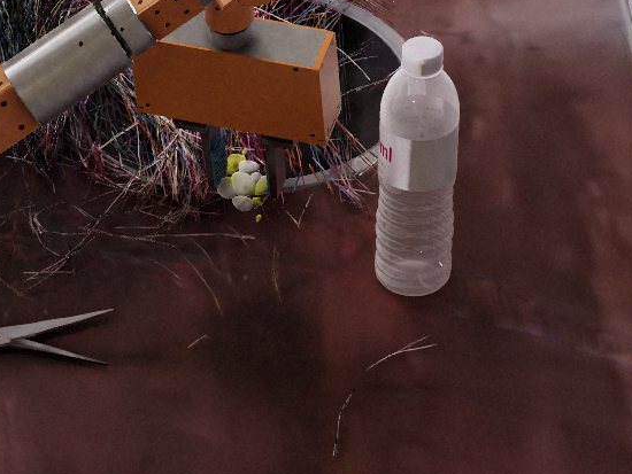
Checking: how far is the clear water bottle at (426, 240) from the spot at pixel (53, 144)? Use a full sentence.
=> Measured point to point, the clear water bottle at (426, 240) and the spot at pixel (53, 144) are 0.36 meters apart.
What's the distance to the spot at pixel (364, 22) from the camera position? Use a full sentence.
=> The spot at pixel (364, 22) has a depth from the camera of 4.86 meters.
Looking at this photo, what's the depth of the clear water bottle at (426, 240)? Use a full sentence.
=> The depth at the clear water bottle at (426, 240) is 4.51 meters.
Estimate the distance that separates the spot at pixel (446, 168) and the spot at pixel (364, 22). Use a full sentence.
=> The spot at pixel (446, 168) and the spot at pixel (364, 22) are 0.41 meters apart.
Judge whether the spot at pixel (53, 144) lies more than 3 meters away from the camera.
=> yes
